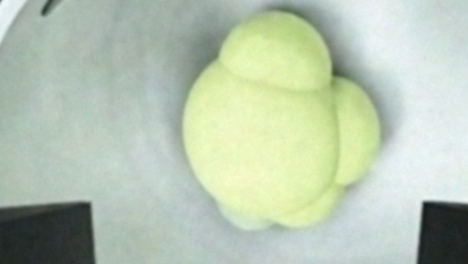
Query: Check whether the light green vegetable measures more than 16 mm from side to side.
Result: yes
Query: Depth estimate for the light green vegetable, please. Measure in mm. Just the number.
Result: 144
